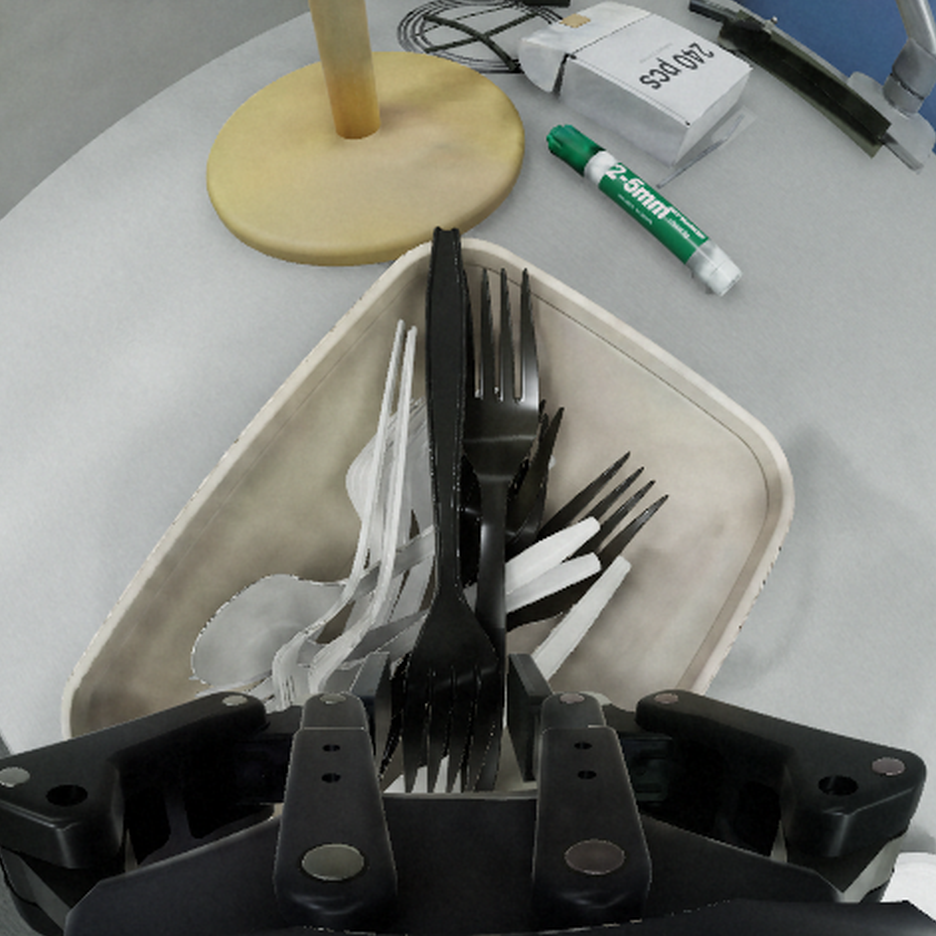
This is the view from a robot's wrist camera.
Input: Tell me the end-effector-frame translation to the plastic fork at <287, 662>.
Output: left 4.9 cm, up 0.4 cm, forward 0.8 cm
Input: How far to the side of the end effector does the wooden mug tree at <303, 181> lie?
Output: left 6.7 cm
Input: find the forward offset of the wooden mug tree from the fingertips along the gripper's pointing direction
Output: 6.1 cm
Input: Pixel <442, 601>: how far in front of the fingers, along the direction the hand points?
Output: 0.5 cm
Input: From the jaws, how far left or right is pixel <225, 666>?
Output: left 7.3 cm
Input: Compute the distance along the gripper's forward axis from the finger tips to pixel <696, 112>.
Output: 5.1 cm
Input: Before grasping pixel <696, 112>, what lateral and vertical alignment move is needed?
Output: right 13.0 cm, up 25.0 cm
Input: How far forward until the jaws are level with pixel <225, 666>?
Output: 1.5 cm
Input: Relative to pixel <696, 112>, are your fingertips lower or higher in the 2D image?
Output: lower
